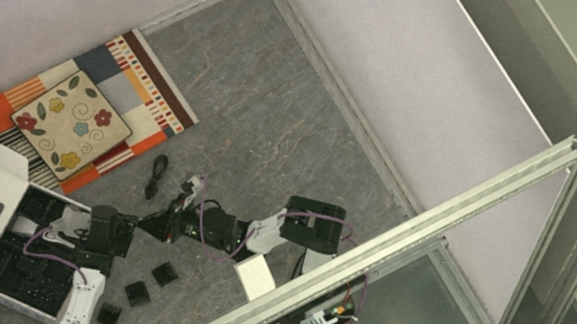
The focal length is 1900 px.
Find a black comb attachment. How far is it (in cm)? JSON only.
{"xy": [137, 287], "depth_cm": 429.6}
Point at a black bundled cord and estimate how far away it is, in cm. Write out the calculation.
Position in the image: (153, 189)
Opposite edges: (149, 198), (163, 154)
Size in the image = √((163 - 149)² + (198 - 154)²) = 46 px
True size ≈ 11.1 cm
Distance from the camera = focal length × true size / size in the image = 1900 × 11.1 / 46 = 458.5 cm
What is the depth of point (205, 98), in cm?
449.7
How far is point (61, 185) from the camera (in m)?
4.38
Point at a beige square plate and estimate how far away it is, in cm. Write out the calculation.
Position in the image: (51, 120)
Opposite edges: (33, 149), (107, 100)
Size in the image = √((107 - 33)² + (149 - 100)²) = 89 px
True size ≈ 20.8 cm
Distance from the camera = focal length × true size / size in the image = 1900 × 20.8 / 89 = 444.0 cm
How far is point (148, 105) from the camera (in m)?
4.48
